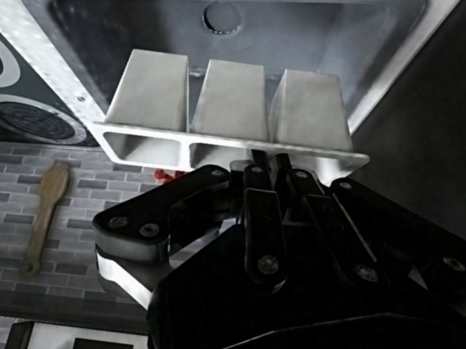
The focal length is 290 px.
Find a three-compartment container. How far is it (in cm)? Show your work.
Location: (304, 107)
Endpoints: (110, 104), (349, 132)
Size in the image = sqrt((349 - 110)**2 + (132 - 104)**2) = 241 px
True size ~ 12.1 cm
Depth = focal length * true size / size in the image = 290 * 12.1 / 241 = 14.6 cm
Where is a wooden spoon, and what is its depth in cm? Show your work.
Location: (54, 186)
Endpoints: (23, 277), (62, 162)
Size in the image = sqrt((62 - 23)**2 + (277 - 162)**2) = 121 px
True size ~ 15.6 cm
Depth = focal length * true size / size in the image = 290 * 15.6 / 121 = 37.4 cm
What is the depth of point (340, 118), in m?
0.15
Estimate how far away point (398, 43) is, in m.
0.20
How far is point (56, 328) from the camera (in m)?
0.24
